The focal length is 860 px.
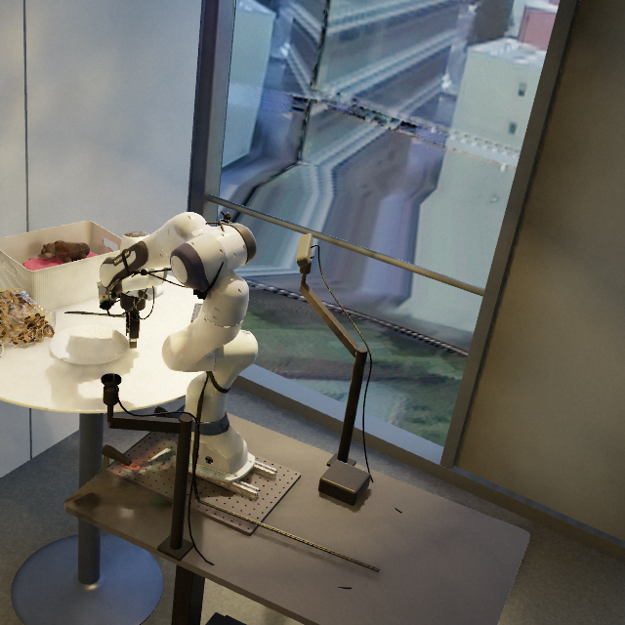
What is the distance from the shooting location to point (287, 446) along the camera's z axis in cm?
260.8

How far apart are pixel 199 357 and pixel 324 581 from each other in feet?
2.093

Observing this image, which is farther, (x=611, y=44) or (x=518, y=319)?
(x=518, y=319)

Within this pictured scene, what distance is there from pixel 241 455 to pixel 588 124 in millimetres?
1837

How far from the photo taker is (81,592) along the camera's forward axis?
310.6cm

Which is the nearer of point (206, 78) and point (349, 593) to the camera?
point (349, 593)

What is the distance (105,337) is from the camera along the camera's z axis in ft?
8.590

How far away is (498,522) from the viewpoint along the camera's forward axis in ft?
7.946

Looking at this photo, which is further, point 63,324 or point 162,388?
point 63,324

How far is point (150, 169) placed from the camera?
3780 millimetres

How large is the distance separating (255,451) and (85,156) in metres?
1.502

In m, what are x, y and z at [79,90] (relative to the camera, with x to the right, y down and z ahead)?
(-0.874, -0.834, 3.239)

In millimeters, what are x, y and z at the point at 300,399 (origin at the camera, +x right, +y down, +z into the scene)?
(-61, 439, 4333)

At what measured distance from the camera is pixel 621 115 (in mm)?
3137

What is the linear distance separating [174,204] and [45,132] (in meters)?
0.938

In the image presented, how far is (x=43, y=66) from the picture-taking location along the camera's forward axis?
3046mm

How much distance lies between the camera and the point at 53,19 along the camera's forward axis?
3.010 meters

